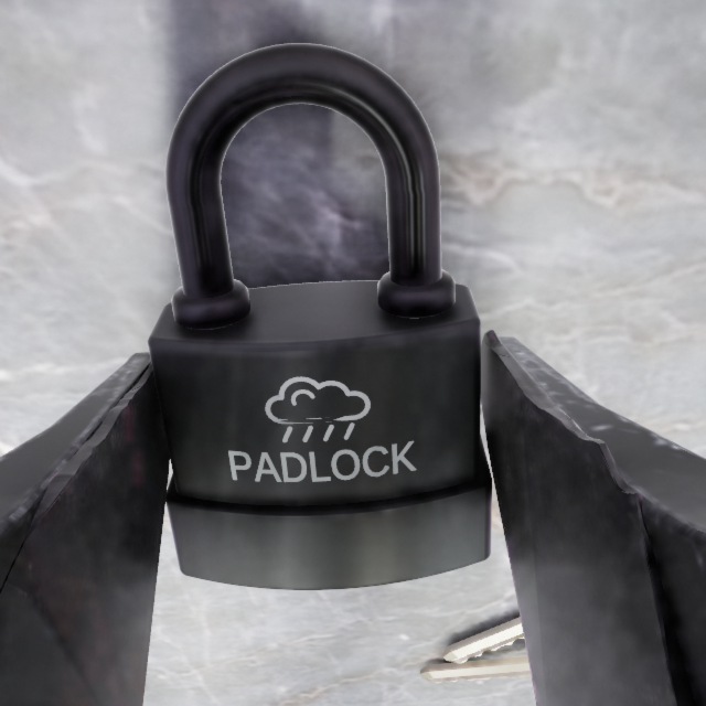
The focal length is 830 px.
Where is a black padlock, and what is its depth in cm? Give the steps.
Position in the image: (386, 384)
Opposite edges: (293, 43), (332, 590)
Size in the image = √((332 − 293)² + (590 − 43)²) = 548 px
Physical size ≈ 8.8 cm
Depth = focal length × physical size / size in the image = 830 × 8.8 / 548 = 13.3 cm
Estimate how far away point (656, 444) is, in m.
0.095
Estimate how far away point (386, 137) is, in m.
0.120
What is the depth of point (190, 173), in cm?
12.2
